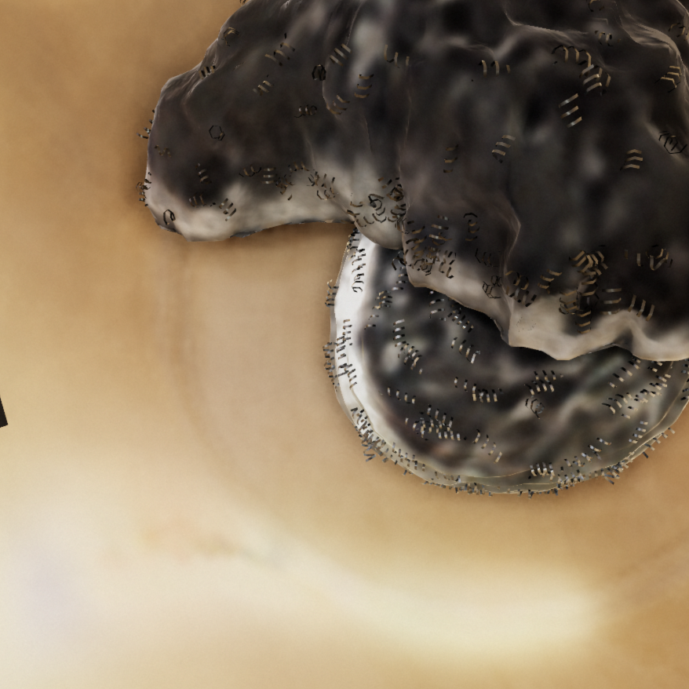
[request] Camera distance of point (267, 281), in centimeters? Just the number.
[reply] 19.2
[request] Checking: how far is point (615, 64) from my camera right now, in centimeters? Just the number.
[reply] 12.0
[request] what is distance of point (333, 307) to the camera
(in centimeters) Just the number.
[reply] 16.8
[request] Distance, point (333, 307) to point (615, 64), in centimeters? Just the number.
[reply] 7.7
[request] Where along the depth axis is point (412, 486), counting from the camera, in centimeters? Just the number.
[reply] 18.1
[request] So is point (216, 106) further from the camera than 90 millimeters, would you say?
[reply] yes
